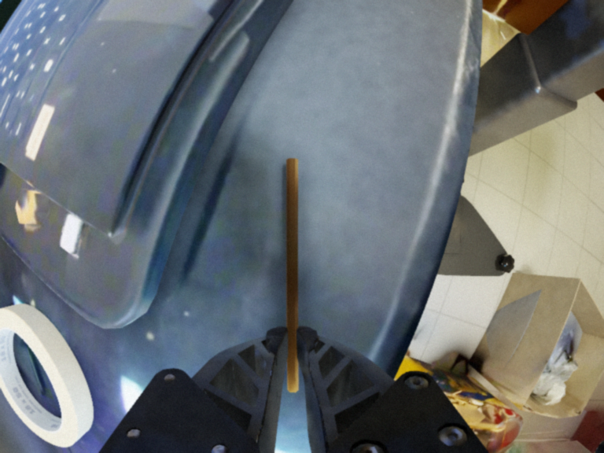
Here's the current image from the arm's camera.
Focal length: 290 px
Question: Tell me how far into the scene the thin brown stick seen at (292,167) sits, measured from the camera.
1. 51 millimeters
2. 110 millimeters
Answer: 2.

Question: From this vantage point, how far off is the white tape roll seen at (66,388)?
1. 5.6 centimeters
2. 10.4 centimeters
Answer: 2.

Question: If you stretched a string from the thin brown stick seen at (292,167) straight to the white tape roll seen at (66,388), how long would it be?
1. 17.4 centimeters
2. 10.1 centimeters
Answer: 1.

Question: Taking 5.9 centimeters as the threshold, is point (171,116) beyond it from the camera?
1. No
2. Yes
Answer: 2.

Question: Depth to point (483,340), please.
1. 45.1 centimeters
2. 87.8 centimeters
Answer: 2.

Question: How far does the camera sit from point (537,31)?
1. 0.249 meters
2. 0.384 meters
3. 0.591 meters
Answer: 1.

